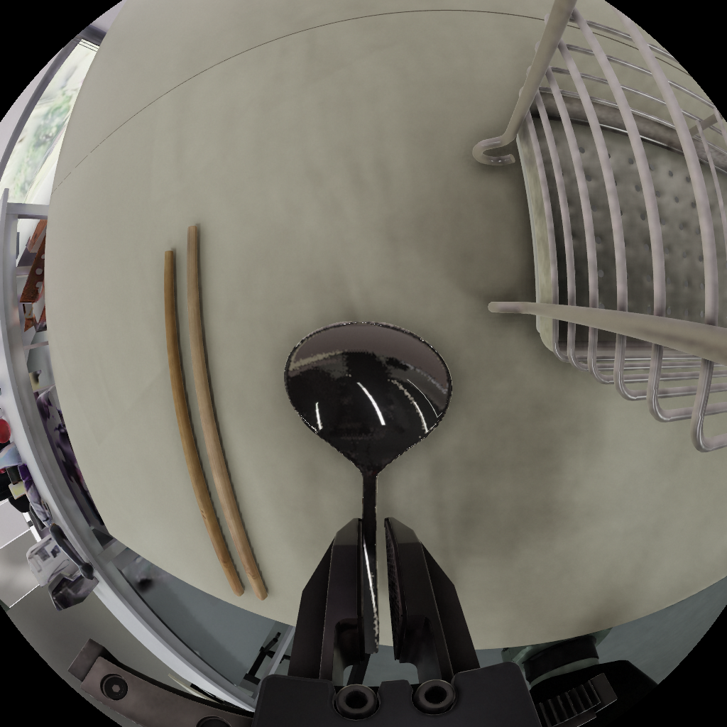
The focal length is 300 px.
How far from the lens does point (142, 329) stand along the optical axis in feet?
0.458

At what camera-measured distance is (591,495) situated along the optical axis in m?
0.103

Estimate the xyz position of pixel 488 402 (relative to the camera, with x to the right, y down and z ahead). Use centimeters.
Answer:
(4.7, 1.5, 10.6)

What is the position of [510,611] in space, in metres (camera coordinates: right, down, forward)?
(0.092, 0.156, 0.127)

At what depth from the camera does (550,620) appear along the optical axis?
12.3cm

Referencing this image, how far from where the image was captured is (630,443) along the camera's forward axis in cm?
9.4

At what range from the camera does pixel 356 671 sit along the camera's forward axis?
65.3cm

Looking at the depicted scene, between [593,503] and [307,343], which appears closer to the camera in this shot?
[307,343]

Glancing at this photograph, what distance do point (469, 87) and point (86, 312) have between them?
0.271 meters

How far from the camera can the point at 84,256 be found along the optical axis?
14.6 centimetres

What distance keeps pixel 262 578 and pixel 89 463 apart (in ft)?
0.707

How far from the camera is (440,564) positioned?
0.128 metres

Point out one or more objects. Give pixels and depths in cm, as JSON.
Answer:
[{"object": "metal spoon", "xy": [365, 415], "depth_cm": 9.2}, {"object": "wooden chopstick", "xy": [231, 521], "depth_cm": 14.3}, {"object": "silver wire basket", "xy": [608, 218], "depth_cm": 6.4}]

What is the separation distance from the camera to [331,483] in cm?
13.0

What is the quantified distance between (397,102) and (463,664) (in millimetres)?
174

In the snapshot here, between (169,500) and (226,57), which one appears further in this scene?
(169,500)

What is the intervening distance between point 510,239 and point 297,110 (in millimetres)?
105

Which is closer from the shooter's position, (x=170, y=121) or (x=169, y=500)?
(x=170, y=121)
